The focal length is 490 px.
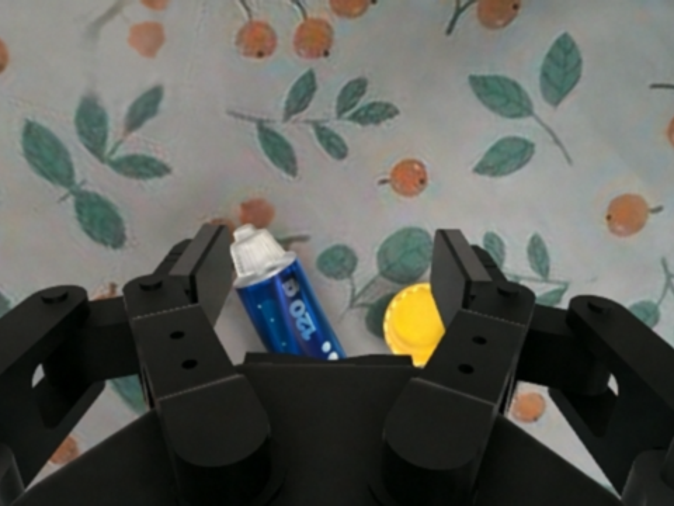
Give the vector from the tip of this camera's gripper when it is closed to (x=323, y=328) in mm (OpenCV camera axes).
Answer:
(-5, 39, 106)

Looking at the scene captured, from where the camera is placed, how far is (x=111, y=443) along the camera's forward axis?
71 mm

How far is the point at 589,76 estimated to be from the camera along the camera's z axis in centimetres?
26.0

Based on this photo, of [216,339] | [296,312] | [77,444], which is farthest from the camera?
[77,444]

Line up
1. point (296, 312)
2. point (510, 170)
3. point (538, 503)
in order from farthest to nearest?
point (510, 170), point (296, 312), point (538, 503)

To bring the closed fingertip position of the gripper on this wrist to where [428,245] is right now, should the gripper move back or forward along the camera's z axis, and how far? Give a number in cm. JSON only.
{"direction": "forward", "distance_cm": 12.7}

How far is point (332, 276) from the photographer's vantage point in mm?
286

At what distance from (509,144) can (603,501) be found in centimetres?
23.2

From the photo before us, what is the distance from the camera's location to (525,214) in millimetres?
278

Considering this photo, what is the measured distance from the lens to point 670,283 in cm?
28.8

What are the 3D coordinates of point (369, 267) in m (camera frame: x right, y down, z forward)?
(0.019, 0.008, 0.285)

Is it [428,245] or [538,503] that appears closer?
[538,503]

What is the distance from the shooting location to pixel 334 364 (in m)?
0.089

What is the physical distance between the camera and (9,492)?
0.074m

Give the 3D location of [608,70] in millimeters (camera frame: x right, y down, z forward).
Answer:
(143, -96, 259)

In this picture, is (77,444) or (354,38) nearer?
(354,38)

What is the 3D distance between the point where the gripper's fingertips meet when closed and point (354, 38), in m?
0.148

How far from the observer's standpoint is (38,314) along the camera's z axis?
3.91 inches

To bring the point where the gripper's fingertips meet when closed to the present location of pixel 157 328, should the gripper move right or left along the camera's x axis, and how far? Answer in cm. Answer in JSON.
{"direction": "left", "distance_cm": 3.0}

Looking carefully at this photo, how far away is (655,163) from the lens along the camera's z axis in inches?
10.61

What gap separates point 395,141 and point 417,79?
0.111 feet

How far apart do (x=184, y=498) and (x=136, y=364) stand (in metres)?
0.057

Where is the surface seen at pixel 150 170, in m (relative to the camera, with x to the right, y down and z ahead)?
(-0.101, -0.045, 0.270)

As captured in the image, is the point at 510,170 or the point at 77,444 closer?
the point at 510,170

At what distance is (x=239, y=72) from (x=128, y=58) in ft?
0.188

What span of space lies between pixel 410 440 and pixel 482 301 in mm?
53

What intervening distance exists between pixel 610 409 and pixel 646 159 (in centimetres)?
21.5
